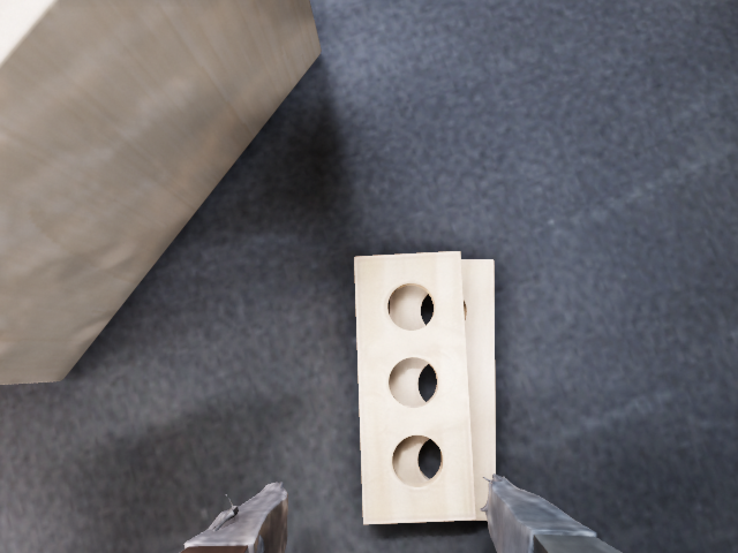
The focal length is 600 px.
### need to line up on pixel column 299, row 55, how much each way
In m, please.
Left: 0.023 meters, up: 0.091 meters.

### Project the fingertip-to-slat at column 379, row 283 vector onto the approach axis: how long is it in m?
0.037 meters.

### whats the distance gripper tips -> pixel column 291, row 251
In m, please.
0.070 meters.

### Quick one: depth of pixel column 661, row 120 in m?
0.174 meters.

